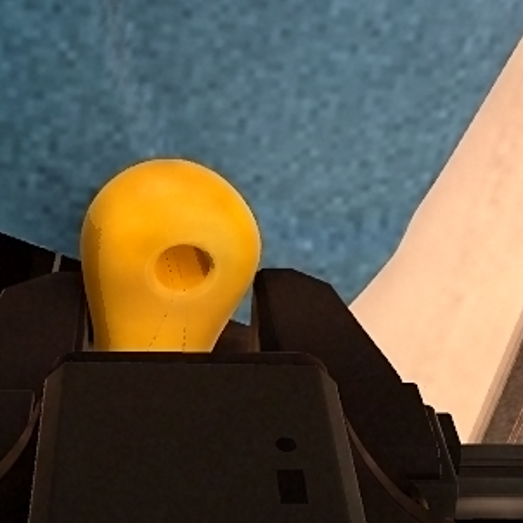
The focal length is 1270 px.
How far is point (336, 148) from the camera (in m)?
0.220
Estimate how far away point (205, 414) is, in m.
0.114
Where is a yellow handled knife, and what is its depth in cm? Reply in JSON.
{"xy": [141, 253], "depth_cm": 17.5}
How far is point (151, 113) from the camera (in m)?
0.214
